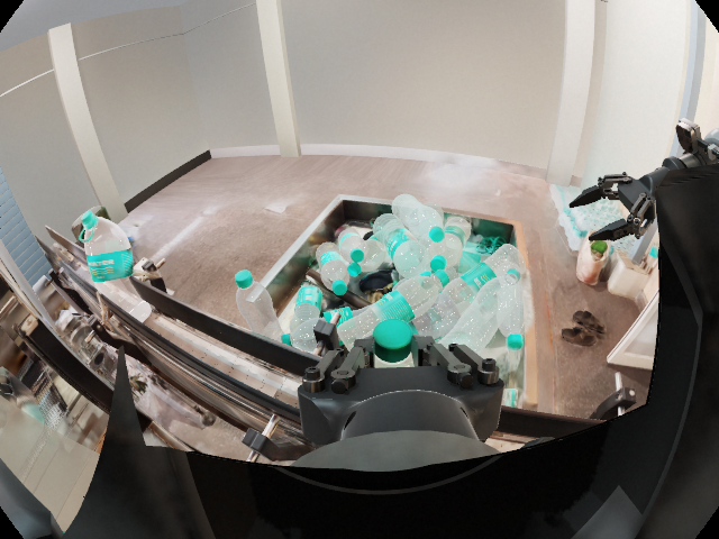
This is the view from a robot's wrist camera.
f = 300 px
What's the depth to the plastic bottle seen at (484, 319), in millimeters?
It's 444 millimeters away.
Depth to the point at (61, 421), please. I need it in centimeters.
Somewhere near 49.2 centimeters.
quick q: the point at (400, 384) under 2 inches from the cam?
No.
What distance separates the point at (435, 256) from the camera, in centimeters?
Looks like 55.7 centimeters.
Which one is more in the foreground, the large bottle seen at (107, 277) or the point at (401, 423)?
The point at (401, 423) is nearer the lens.
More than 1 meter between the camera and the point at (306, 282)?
No.
